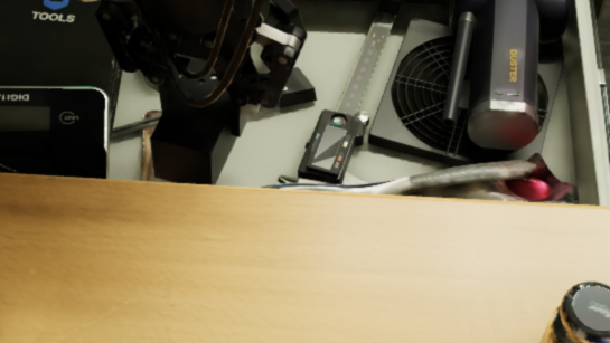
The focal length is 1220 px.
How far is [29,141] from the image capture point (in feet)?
2.81

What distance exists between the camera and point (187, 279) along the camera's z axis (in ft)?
2.19

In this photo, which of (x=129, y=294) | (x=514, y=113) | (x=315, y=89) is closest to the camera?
(x=129, y=294)

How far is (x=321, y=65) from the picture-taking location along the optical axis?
0.97 metres

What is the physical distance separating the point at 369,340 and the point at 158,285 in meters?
0.12

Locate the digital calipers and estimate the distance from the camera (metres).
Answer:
(331, 136), 0.905 metres

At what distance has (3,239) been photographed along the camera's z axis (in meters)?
0.68

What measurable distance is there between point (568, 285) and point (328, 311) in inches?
5.17

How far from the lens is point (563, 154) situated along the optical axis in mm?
920

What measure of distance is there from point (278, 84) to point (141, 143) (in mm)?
172

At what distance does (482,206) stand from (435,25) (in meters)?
0.32

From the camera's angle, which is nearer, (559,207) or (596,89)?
(559,207)

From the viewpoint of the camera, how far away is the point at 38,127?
2.863ft

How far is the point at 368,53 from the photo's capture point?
97.0 centimetres

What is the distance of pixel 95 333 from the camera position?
2.121ft

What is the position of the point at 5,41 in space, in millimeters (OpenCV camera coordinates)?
(-234, -101, 938)

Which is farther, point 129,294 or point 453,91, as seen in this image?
point 453,91

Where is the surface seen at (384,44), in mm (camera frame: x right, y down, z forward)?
(63, -102, 976)
